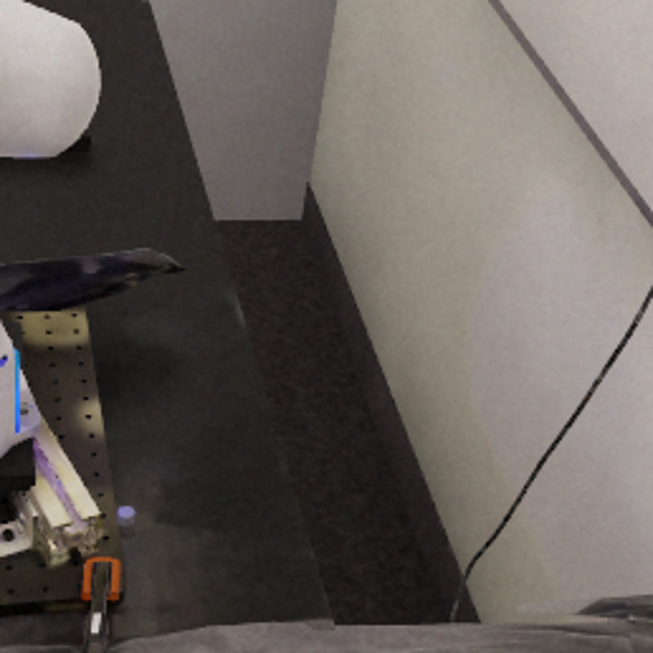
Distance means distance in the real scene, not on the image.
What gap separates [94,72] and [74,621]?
0.428 m

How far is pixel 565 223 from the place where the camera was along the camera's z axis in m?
1.801

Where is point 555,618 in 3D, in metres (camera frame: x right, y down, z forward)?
(0.278, 0.353, 1.860)

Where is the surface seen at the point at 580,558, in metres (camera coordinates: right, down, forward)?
(0.297, 0.269, 1.783)

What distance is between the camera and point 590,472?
1749mm

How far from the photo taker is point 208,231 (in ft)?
5.469

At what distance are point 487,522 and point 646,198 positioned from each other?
649mm

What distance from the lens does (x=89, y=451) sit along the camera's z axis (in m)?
1.334

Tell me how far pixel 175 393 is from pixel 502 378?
69.1 cm

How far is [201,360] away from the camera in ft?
4.852

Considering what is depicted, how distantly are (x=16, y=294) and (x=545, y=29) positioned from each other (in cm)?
78.0

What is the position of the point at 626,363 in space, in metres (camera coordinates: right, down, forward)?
(0.326, 0.040, 1.650)

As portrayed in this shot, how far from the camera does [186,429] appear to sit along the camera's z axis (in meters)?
1.394

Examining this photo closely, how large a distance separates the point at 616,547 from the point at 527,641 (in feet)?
1.622

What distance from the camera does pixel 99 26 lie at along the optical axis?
80.61 inches

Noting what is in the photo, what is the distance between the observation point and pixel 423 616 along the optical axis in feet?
7.357

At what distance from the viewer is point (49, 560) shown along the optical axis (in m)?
1.225
